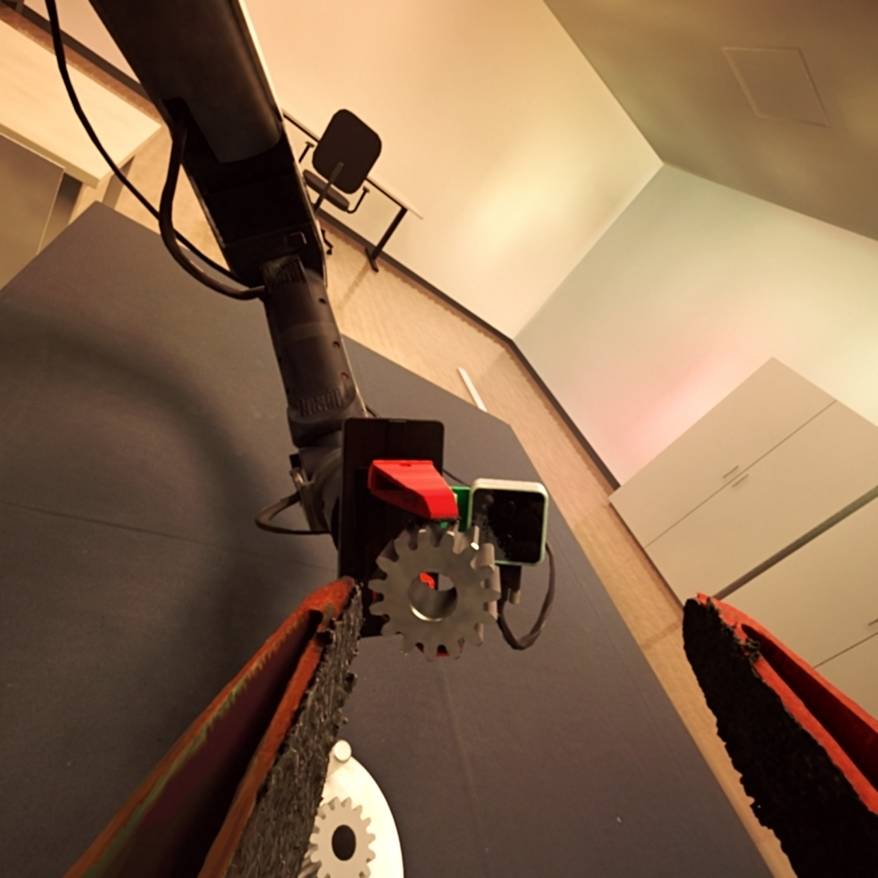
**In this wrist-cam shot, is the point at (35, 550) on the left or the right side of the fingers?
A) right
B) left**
B

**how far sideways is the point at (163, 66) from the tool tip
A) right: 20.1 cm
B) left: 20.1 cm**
B

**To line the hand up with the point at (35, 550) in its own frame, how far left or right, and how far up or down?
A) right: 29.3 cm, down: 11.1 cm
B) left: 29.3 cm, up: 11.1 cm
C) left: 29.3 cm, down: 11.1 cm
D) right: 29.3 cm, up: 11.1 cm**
C

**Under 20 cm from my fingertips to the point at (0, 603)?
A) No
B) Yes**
A

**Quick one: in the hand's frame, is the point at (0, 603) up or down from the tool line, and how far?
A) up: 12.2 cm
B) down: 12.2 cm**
B

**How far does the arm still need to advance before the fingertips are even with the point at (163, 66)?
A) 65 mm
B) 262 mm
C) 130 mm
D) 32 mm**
B

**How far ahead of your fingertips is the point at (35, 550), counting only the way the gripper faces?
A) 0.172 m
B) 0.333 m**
A

